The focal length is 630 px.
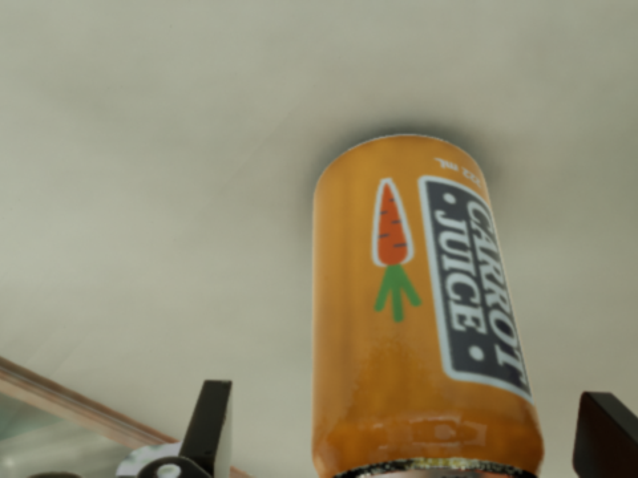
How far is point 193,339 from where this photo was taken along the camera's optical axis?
29.8cm

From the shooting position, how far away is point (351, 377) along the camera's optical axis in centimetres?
14.8

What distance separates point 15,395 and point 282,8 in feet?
0.938

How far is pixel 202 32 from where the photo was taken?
168 mm

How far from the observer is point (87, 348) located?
0.306 metres

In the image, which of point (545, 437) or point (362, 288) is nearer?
point (362, 288)

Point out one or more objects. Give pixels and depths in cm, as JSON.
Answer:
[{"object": "orange can", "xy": [382, 274], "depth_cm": 16.1}]

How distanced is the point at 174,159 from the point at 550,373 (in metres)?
0.222

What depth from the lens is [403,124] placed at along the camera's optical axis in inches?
7.62

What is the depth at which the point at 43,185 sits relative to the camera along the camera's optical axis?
214mm

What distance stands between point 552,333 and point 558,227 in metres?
0.078

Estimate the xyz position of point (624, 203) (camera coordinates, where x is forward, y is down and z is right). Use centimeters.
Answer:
(22.2, -1.2, 10.5)

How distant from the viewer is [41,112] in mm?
189

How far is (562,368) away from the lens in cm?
31.7

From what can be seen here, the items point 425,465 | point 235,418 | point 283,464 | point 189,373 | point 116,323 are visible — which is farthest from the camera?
point 283,464

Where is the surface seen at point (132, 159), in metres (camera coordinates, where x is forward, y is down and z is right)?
(0.205, -0.026, -0.062)

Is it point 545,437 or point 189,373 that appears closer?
point 189,373

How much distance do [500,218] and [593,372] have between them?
13.8 cm
